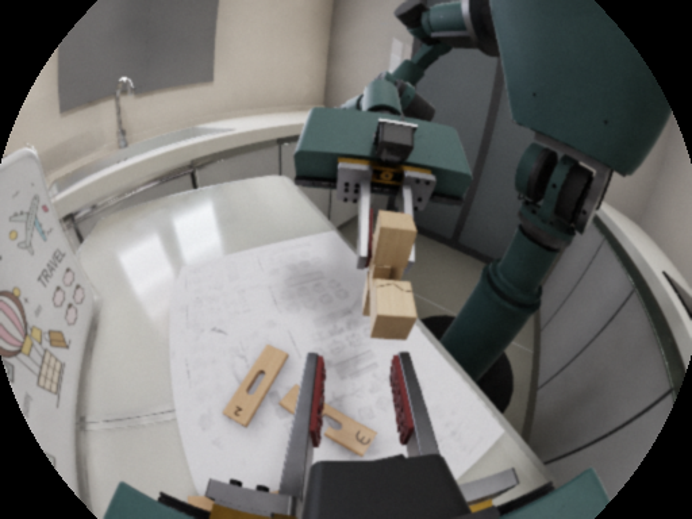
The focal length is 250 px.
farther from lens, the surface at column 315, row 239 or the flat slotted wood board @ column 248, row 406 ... The surface at column 315, row 239.
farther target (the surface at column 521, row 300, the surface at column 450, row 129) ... The surface at column 521, row 300.
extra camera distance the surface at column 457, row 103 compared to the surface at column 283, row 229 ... 82 cm.
